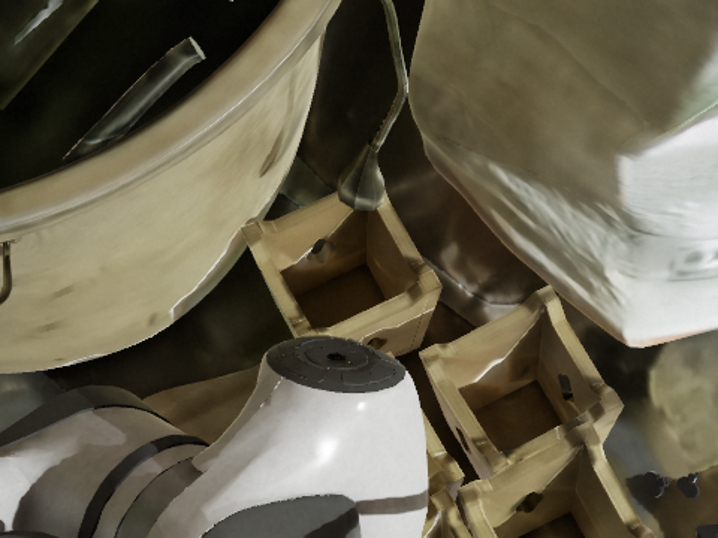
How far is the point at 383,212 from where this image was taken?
7.223 feet

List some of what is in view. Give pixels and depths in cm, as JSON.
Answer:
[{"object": "large beige bucket", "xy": [183, 183], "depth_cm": 200.2}]

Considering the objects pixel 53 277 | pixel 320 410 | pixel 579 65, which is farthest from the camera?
pixel 53 277

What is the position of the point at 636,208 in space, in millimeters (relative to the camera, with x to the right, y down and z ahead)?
(163, -36, 2086)

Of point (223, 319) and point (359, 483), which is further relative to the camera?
point (223, 319)

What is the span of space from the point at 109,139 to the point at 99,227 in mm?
149

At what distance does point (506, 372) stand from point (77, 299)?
0.291 meters

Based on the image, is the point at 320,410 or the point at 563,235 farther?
the point at 563,235

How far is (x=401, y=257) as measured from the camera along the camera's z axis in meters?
2.196

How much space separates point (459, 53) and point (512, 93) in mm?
38

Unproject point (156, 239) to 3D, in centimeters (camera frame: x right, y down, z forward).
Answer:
(-11.8, -1.7, 206.9)

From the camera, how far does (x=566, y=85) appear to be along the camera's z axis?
1947 millimetres

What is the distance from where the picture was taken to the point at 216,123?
1847 millimetres

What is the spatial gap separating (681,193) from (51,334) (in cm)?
40.4

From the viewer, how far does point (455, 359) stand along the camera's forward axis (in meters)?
2.173

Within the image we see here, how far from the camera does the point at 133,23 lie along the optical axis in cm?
199.3

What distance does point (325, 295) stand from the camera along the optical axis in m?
2.294

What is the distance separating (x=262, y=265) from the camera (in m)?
2.192
